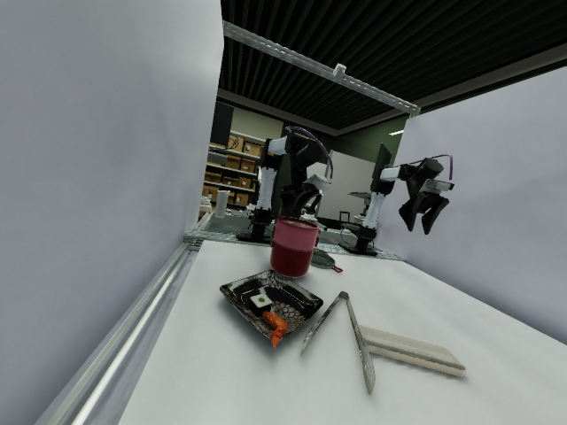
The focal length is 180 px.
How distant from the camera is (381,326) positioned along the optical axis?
0.457 metres

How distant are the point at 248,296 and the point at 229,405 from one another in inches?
8.67

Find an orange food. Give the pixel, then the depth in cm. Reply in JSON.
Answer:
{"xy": [271, 317], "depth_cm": 37.4}

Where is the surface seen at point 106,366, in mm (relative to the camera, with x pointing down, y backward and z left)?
(228, -271, 262)

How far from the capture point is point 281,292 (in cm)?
49.4

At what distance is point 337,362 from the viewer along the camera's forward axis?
331mm

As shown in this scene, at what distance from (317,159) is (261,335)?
1.522 ft

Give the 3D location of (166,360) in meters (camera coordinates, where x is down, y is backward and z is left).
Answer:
(0.222, -0.274, 0.176)

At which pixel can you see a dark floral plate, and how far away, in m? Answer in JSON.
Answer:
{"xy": [289, 300], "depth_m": 0.468}

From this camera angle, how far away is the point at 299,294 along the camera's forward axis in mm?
492

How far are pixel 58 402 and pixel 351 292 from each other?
2.022 ft

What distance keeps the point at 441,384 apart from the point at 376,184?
79.4 centimetres

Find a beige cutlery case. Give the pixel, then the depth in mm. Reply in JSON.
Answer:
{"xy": [393, 344], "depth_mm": 370}

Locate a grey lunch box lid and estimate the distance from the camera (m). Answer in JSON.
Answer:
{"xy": [317, 260], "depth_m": 0.749}

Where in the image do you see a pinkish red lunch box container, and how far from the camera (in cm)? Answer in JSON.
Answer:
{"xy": [306, 237], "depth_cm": 57.2}

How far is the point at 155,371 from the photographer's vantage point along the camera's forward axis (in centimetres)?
25.7

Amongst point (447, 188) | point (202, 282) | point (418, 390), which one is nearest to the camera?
point (418, 390)

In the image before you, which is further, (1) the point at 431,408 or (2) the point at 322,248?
(2) the point at 322,248

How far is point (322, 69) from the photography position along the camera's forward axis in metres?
1.037

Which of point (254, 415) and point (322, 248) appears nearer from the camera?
point (254, 415)

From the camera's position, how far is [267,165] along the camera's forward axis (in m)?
0.826

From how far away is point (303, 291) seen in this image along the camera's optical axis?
49.7cm
